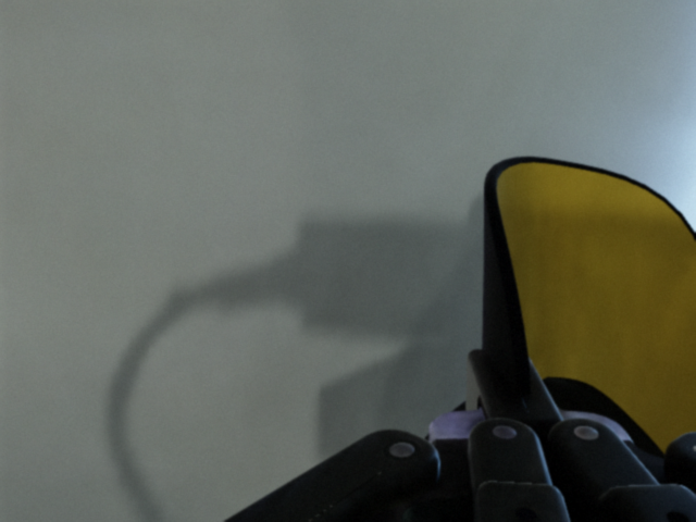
**Which is nearest the camera out of the point at (119, 467) and the point at (672, 331)?**
The point at (119, 467).

**How far back from the lens is the point at (535, 158)? Round it.**
22cm.

**The point at (672, 331) from the point at (265, 444), distance? Round it.**
15cm.

